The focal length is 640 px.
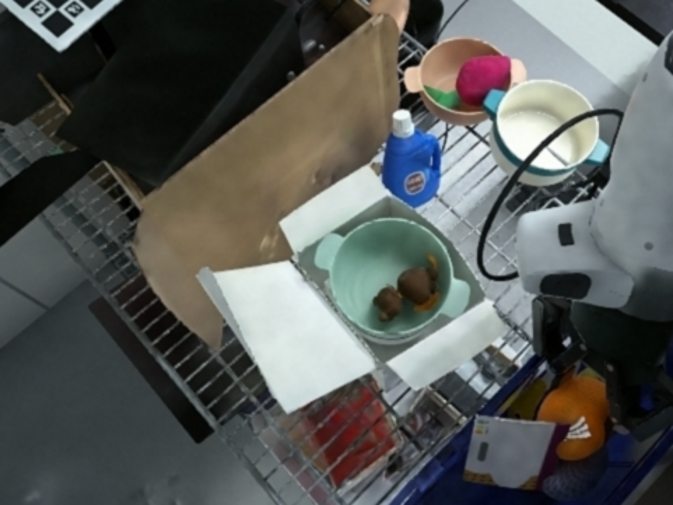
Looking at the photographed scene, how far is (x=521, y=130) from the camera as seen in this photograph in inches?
32.00

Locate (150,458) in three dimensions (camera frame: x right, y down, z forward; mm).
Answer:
(-398, 440, 1403)

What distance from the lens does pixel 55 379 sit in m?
1.476

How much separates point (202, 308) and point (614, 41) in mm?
1545

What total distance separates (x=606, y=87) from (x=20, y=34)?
4.986 feet

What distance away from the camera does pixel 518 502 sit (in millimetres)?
654

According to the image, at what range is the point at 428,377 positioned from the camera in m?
0.568

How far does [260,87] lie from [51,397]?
112.1 cm

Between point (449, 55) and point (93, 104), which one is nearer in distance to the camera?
point (93, 104)

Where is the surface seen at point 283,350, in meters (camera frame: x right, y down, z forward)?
(-0.044, 0.081, 0.535)

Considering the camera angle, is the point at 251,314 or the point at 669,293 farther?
the point at 251,314

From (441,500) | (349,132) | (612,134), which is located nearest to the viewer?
(441,500)

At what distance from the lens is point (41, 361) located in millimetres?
1493

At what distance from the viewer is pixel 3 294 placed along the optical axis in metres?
1.379

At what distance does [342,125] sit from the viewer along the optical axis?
0.705 meters

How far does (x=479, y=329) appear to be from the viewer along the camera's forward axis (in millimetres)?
582

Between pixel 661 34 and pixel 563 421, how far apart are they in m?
0.577
